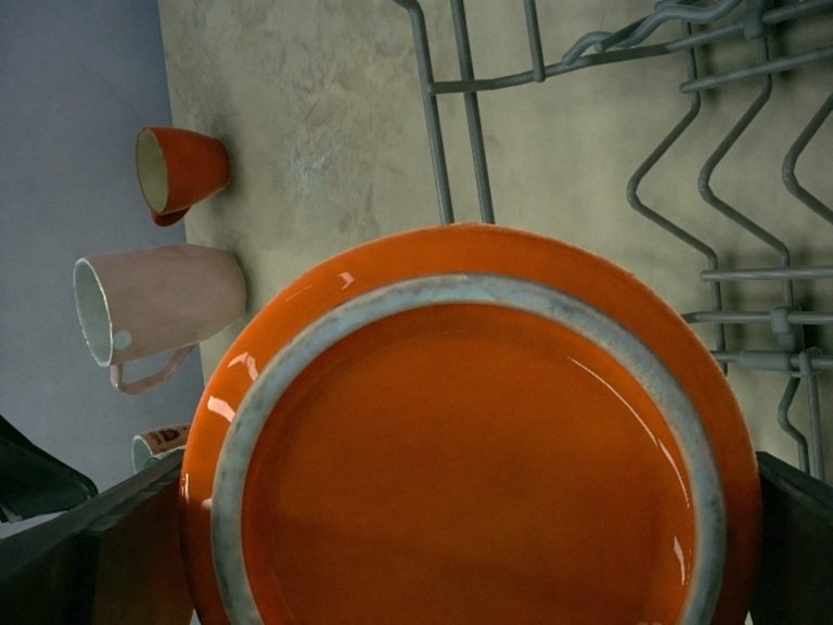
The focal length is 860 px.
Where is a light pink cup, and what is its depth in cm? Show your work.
Position in the image: (127, 303)
Opposite edges: (82, 329), (245, 306)
Size in the image = sqrt((245 - 82)^2 + (329 - 306)^2) = 165 px
Physical size: about 12.7 cm
Distance from the camera = focal length * physical size / size in the image = 860 * 12.7 / 165 = 66.2 cm
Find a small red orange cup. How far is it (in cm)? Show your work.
Position in the image: (180, 166)
Opposite edges: (138, 176), (231, 176)
Size in the image = 231 - 138 = 93 px
Physical size: about 7.4 cm
Distance from the camera = focal length * physical size / size in the image = 860 * 7.4 / 93 = 68.4 cm
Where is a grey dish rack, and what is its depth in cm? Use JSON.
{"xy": [796, 367], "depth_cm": 30.1}
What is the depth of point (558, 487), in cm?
11.9
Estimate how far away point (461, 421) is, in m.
0.120
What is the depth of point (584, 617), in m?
0.119
